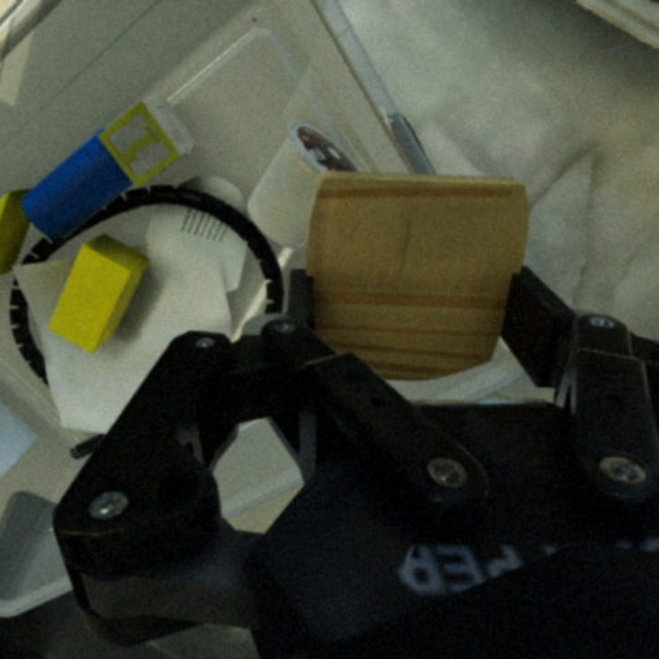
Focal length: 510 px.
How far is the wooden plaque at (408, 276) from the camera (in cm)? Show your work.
Real size ≈ 6.1 cm
Opposite edges: (306, 273), (510, 280)
Size in pixels = √((510 − 306)² + (280 − 273)²) = 204 px
Distance from the camera = focal length × real size / size in pixels = 510 × 6.1 / 204 = 15.2 cm
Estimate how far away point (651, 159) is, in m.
0.253
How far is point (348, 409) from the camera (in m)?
0.086
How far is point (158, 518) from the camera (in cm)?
7.2
